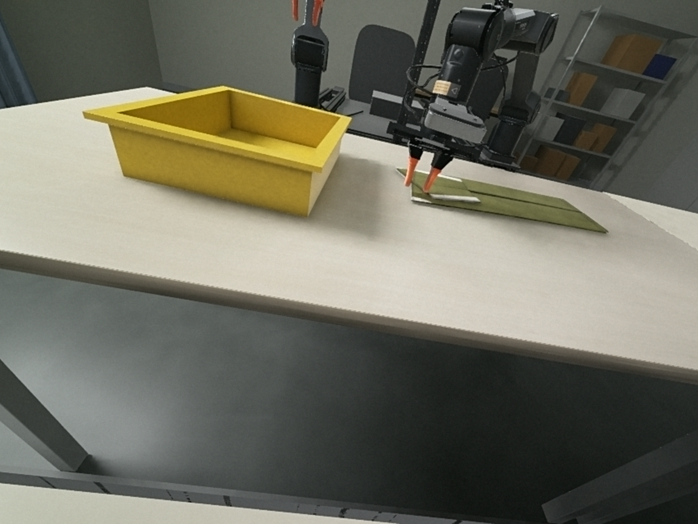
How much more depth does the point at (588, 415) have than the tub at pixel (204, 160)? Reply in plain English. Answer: by 70 centimeters
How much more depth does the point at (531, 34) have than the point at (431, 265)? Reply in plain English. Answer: by 14 centimeters
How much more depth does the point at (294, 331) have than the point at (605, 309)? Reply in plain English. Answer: by 81 centimeters
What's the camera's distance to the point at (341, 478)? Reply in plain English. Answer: Estimated at 80 centimeters.
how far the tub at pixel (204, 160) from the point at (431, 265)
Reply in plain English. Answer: approx 32 centimeters
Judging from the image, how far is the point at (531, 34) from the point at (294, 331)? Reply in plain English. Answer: Best guess: 111 centimeters.
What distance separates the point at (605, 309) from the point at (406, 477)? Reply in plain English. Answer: It comes to 75 centimeters.
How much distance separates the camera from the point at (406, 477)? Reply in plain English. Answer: 82 centimeters.
